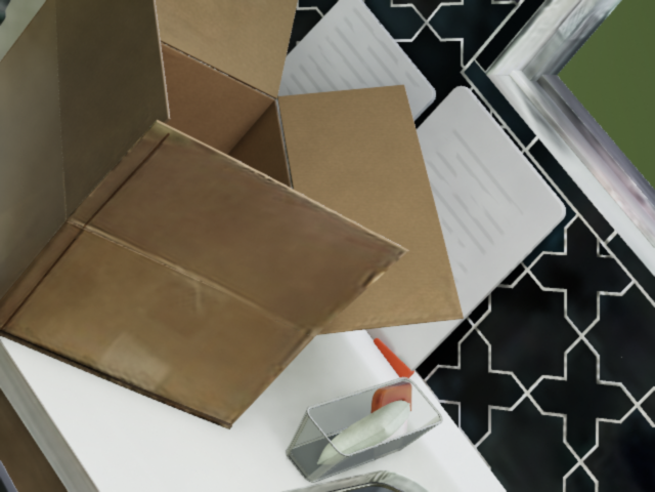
From where this photo was taken, how far away is the clear sponge caddy @ x=317, y=447?
Answer: Approximately 2.3 meters.
Note to self: check how much farther point x=379, y=67 is from the camera than point x=30, y=175.
Answer: 0.4 meters behind.
I need to know which is nearer the camera, point x=120, y=292 or point x=434, y=83.
Answer: Point x=120, y=292, I think.
Taking 1 meter as the threshold, is point x=433, y=8 beyond it from the camera?
Answer: Yep.
what depth is point x=282, y=488 at
Answer: About 2.3 meters from the camera.
how far away is point x=253, y=378 from the camera in this shot
Answer: 2.2 meters, roughly.
